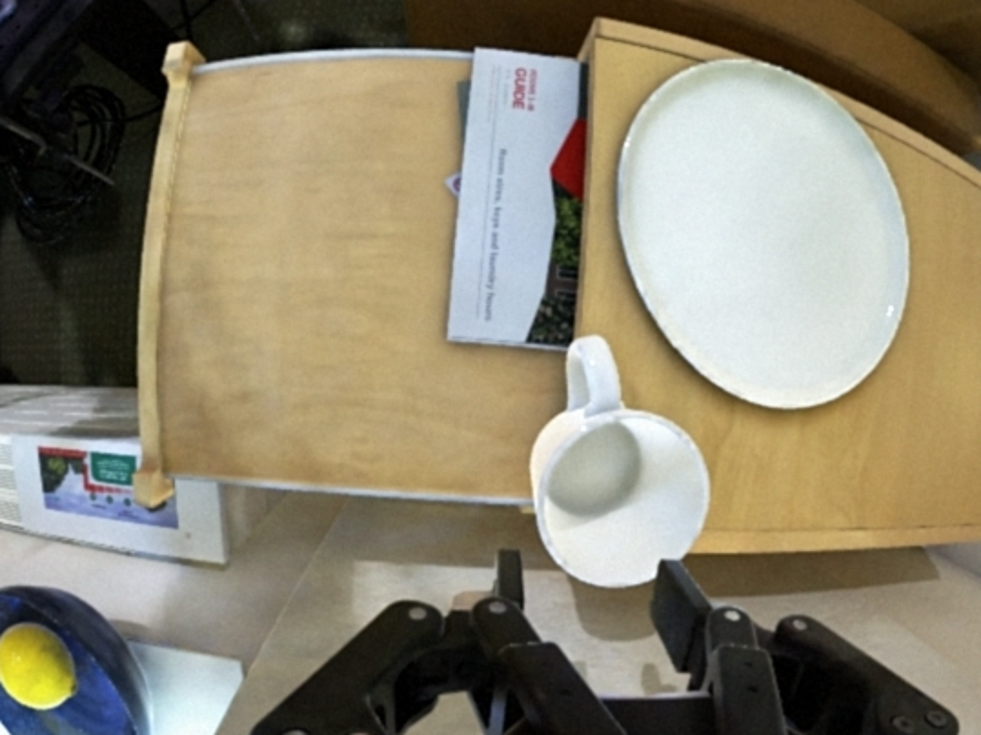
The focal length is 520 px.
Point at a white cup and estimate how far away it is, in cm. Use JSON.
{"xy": [608, 464], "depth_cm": 34.3}
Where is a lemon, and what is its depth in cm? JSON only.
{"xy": [19, 659], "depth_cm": 24.8}
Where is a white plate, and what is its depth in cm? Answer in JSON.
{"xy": [719, 195], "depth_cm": 30.7}
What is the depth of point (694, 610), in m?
0.127
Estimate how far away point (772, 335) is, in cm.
32.8
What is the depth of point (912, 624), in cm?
42.0
